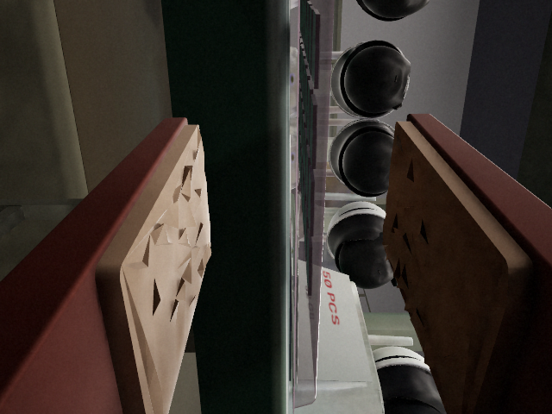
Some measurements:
The spot at pixel (x=548, y=398) has a depth from the camera of 0.03 m.
Measured point to point, the spot at pixel (x=53, y=48) and the spot at pixel (x=320, y=413) are 1.46 m apart.
The distance between the lens and the spot at pixel (x=53, y=48) is 1.42 m.
